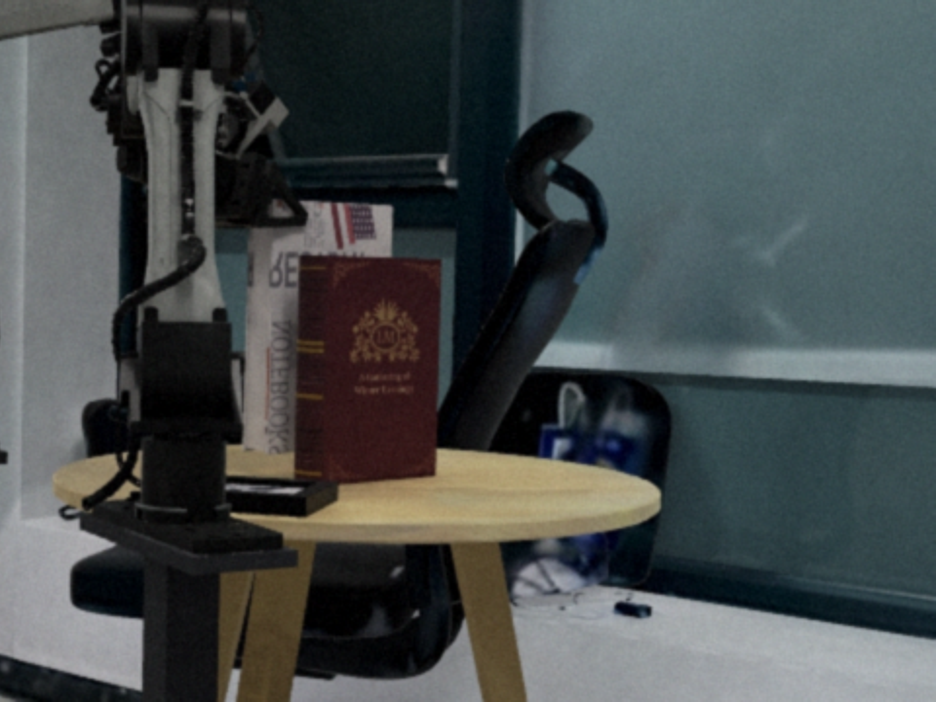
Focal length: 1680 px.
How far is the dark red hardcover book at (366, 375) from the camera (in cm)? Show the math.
Physical size ~ 22.4 cm
Edge pixels: (364, 483), (370, 257)
Size in the image = sqrt((370 - 364)**2 + (483 - 257)**2) = 226 px
Depth = focal length * physical size / size in the image = 1680 * 22.4 / 226 = 166.5 cm
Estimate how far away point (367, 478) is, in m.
1.674
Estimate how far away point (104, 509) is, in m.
1.282
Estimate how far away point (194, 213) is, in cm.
124.5
